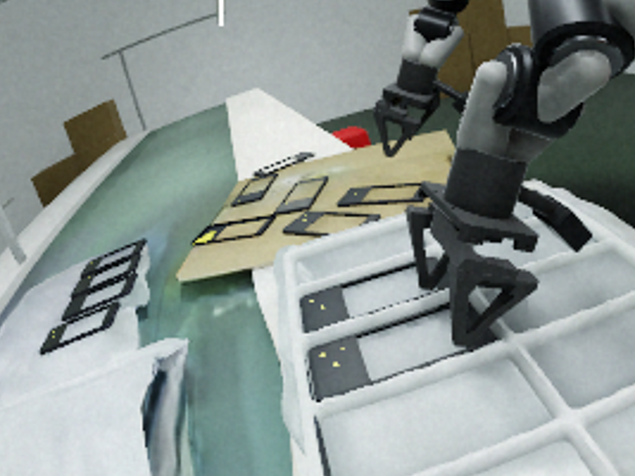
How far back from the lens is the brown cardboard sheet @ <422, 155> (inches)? 37.8 in
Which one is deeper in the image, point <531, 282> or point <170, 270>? point <170, 270>
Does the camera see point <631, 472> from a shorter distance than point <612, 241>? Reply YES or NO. YES
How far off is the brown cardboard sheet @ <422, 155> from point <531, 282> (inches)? 27.8 in
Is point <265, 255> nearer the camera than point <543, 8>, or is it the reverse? point <543, 8>
